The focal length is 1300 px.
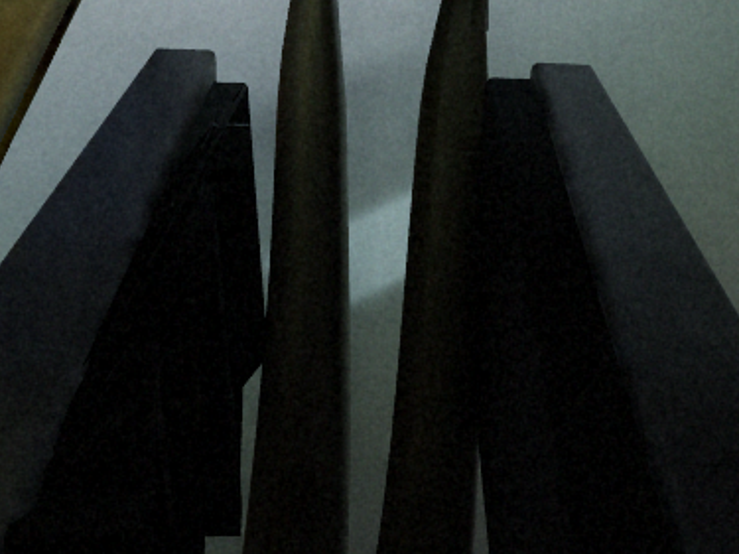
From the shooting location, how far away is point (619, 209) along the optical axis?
0.205ft

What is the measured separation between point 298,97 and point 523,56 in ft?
0.16

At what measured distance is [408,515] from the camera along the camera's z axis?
78mm

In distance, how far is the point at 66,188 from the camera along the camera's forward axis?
0.205 ft

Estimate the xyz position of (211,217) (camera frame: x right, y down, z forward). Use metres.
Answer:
(-0.008, -0.003, 0.065)

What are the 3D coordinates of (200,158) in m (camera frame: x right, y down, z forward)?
(-0.009, -0.006, 0.067)

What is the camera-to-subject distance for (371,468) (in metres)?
0.12

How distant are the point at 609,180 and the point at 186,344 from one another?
0.02 metres

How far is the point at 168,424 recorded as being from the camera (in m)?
0.06

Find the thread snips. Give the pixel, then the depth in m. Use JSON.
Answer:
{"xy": [436, 466], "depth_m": 0.079}

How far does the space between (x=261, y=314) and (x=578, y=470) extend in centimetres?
4.2

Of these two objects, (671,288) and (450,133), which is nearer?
(671,288)

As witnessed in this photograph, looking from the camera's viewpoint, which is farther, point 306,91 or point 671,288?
point 306,91

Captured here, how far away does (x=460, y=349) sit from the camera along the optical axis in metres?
0.08

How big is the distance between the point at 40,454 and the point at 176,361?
1.1 centimetres

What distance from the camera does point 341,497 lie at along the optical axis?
81 millimetres

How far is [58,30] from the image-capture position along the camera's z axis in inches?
5.04
